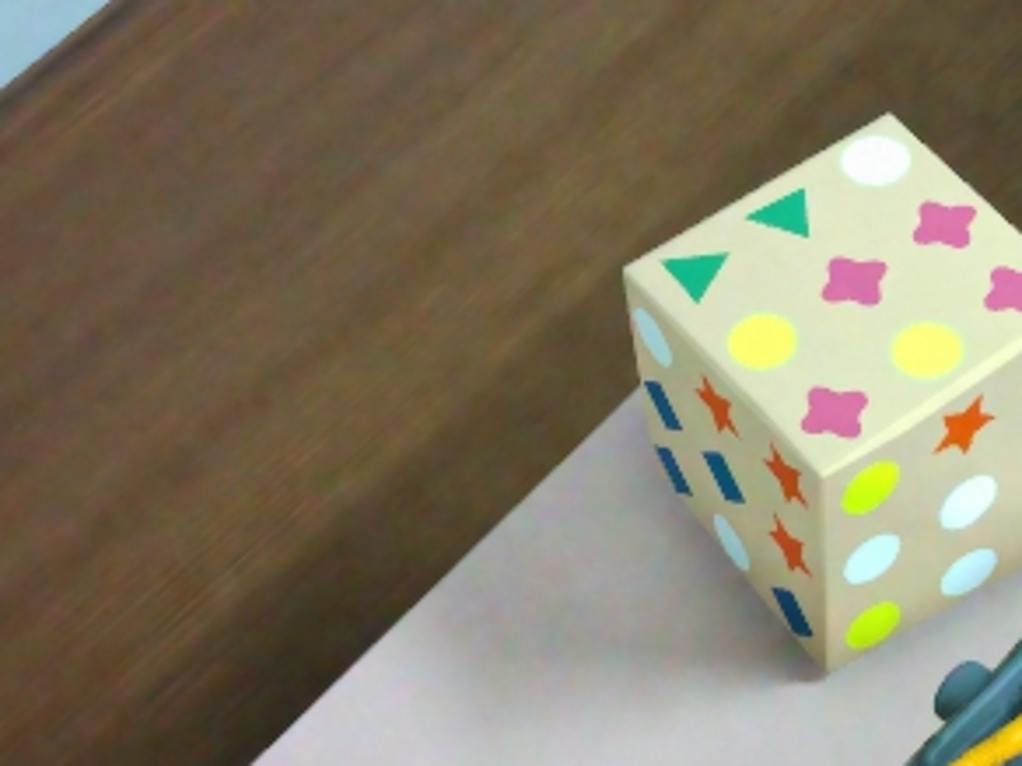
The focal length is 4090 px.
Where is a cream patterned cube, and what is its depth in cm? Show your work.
Location: (834, 477)
Endpoints: (758, 189), (990, 583)
Size in the image = √((990 − 758)² + (583 − 189)²) = 457 px
Actual size ≈ 7.7 cm
Depth = focal length × actual size / size in the image = 4090 × 7.7 / 457 = 68.9 cm
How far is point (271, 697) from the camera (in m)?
0.822
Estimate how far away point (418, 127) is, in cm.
91.2
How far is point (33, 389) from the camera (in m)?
0.872
